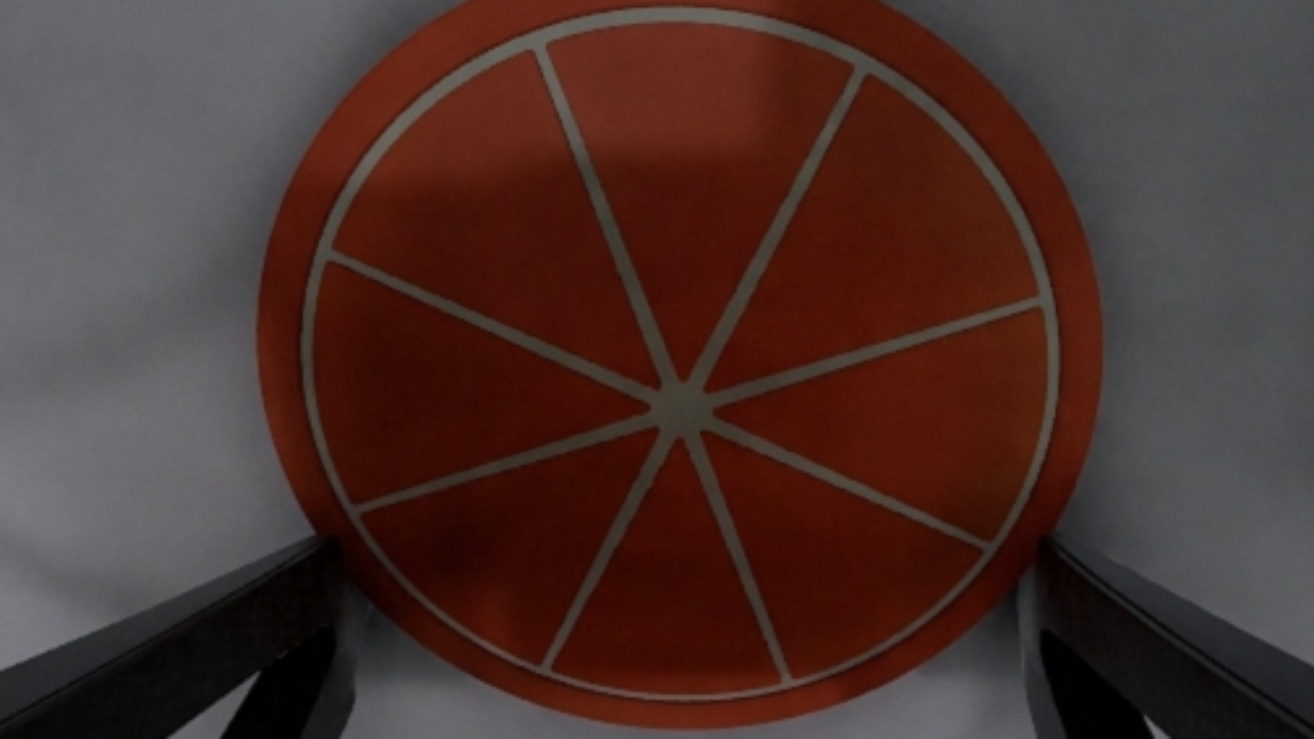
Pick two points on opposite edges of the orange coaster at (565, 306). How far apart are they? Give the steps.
Real size ≈ 9.7 cm
Edges: (256, 340), (1102, 340)
Size in pixels = 1102 - 256 = 846 px
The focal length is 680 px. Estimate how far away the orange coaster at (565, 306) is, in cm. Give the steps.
Distance from the camera = focal length × real size / size in pixels = 680 × 9.7 / 846 = 7.8 cm
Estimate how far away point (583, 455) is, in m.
0.08
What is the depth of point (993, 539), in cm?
8.6
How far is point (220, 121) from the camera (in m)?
0.08
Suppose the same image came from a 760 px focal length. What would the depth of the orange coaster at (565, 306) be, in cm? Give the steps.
Distance from the camera = focal length × real size / size in pixels = 760 × 9.7 / 846 = 8.7 cm
